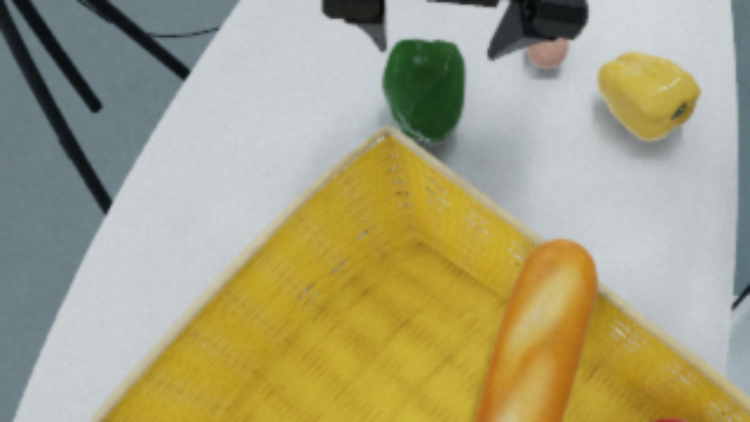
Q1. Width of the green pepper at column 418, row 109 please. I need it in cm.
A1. About 7.5 cm, judging by the image.

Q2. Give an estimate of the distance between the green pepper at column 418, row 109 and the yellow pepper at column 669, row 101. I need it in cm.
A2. About 22.0 cm, straight-line.

